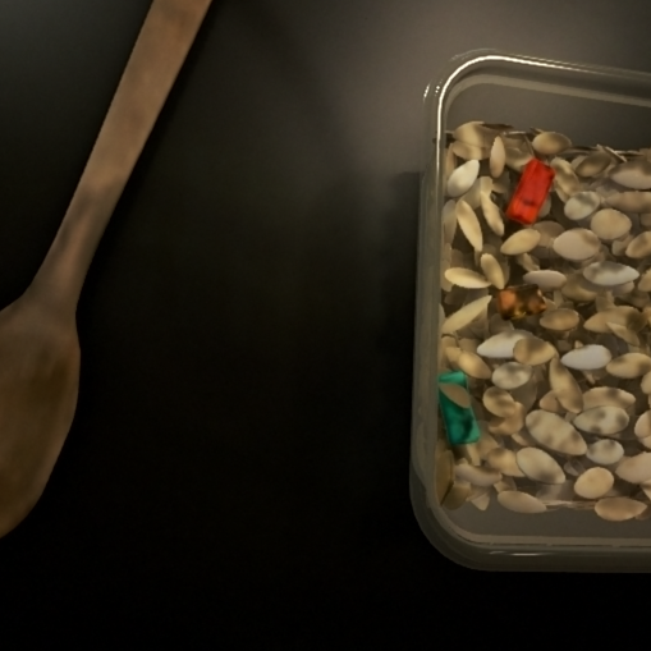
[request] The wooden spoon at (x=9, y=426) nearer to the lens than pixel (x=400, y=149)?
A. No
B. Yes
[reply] B. Yes
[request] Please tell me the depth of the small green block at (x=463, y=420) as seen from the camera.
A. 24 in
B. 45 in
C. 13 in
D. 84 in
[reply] C. 13 in
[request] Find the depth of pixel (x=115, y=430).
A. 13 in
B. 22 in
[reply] A. 13 in
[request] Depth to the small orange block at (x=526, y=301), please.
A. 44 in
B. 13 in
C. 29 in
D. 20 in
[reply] B. 13 in
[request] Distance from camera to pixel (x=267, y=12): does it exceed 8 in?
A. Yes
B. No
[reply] A. Yes
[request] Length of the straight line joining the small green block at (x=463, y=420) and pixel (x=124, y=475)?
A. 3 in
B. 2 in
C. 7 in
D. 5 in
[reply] D. 5 in
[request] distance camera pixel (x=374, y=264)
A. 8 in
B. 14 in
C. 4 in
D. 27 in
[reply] B. 14 in
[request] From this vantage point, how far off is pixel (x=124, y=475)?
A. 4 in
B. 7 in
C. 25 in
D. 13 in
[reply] D. 13 in
